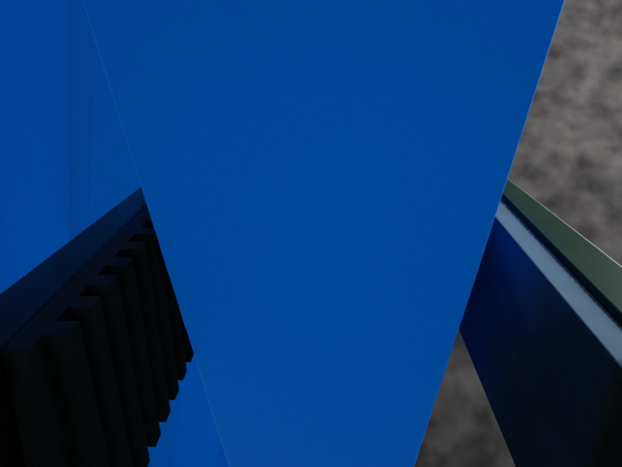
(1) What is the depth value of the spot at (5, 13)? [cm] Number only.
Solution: 15.6
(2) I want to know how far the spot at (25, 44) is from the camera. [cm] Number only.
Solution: 16.5
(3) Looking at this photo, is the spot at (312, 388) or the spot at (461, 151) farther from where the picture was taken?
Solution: spot at (312, 388)
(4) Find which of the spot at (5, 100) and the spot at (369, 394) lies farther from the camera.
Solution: spot at (5, 100)
